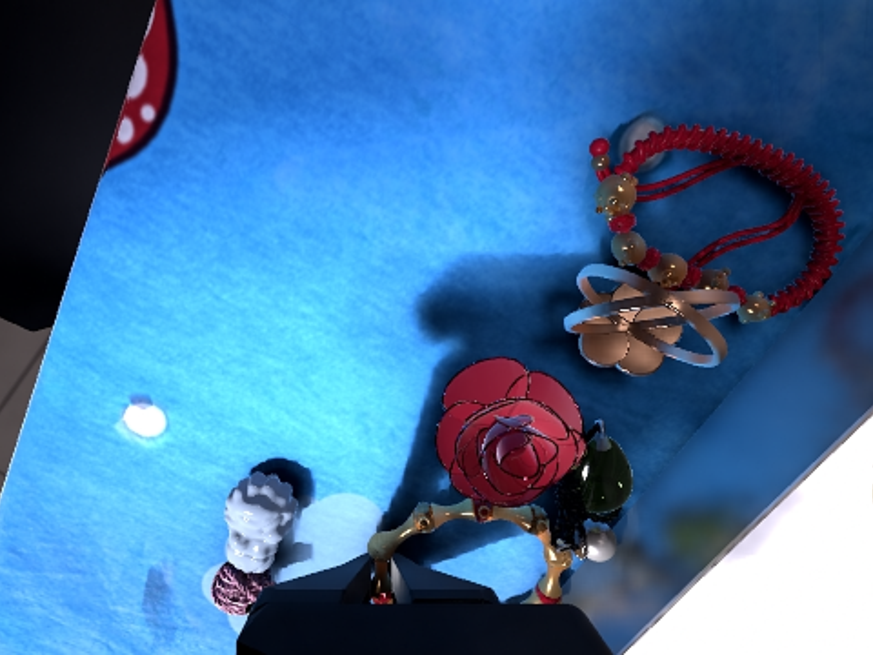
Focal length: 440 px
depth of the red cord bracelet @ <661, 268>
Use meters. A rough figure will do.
around 0.12 m
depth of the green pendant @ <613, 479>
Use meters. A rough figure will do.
around 0.14 m
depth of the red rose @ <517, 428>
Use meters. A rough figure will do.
around 0.12 m
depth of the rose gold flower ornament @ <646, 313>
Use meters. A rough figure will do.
around 0.12 m
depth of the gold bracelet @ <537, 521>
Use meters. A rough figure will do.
around 0.15 m
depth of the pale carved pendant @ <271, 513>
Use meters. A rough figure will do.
around 0.14 m
